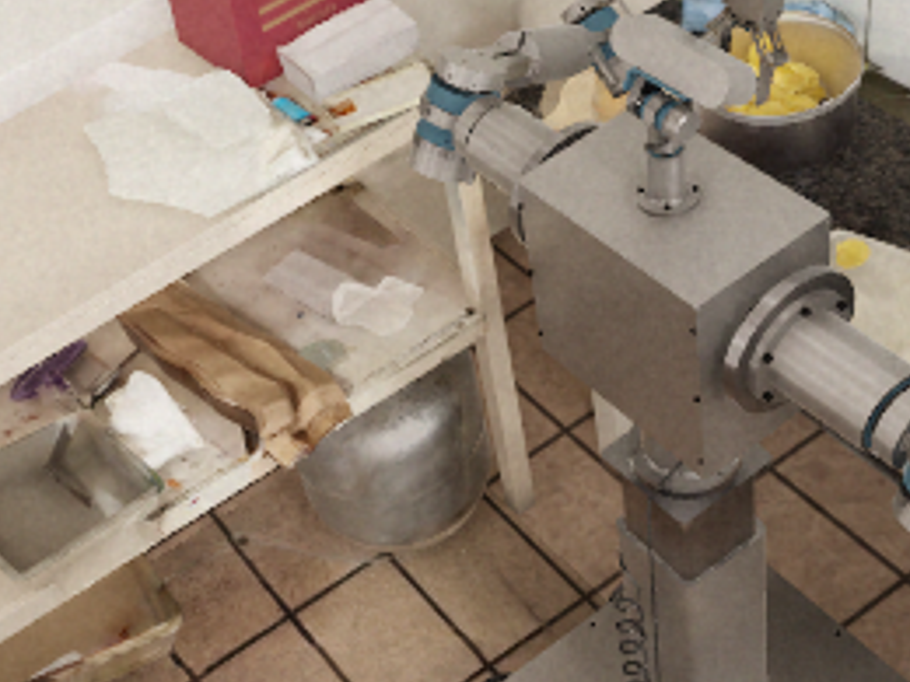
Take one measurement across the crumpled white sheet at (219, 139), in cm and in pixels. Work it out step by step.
True size ≈ 29.3 cm
Opposite edges: (109, 186), (282, 113)
Apparent size = √((282 - 109)² + (186 - 113)²) = 188 px
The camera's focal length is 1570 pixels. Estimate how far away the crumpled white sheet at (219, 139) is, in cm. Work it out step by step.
Distance = focal length · true size / apparent size = 1570 · 29.3 / 188 = 244.7 cm
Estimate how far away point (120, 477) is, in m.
2.68
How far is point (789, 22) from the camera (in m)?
2.44
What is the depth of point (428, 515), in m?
3.05
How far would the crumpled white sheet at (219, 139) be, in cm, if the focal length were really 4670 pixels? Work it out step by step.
Distance = focal length · true size / apparent size = 4670 · 29.3 / 188 = 727.8 cm
